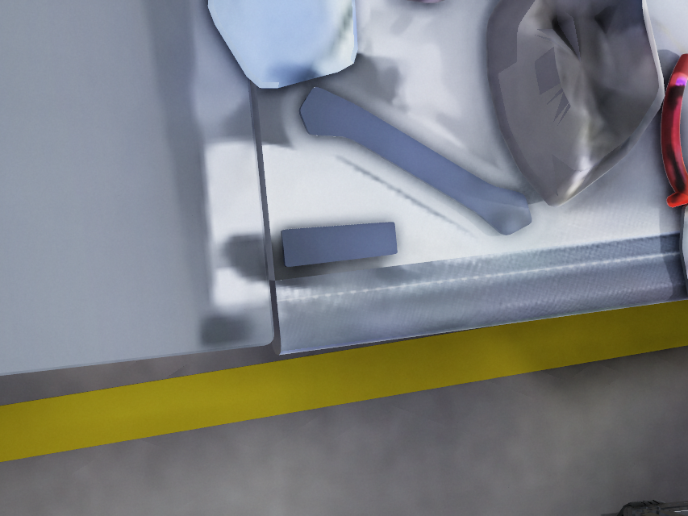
Am I right that the spot at (275, 207) is closer to the camera than the spot at (232, 484), or not?
Yes.
Am I right that the spot at (283, 497) is closer to the camera than the grey-brown bag at (577, 130), or not?
No.
Am I right that the spot at (394, 366) is closer to the camera than the spot at (213, 39), or not?
No.
What's the range from the camera to the blue-grey wrench at (486, 200)?
Around 1.23 m.
What distance separates the spot at (175, 339) from the camera?
Around 1.18 m.
Depth estimate for the blue-grey block at (306, 247), please.
Around 1.20 m.
Tell me the distance between the spot at (394, 366) and the blue-grey block at (306, 247).
Around 0.82 m.
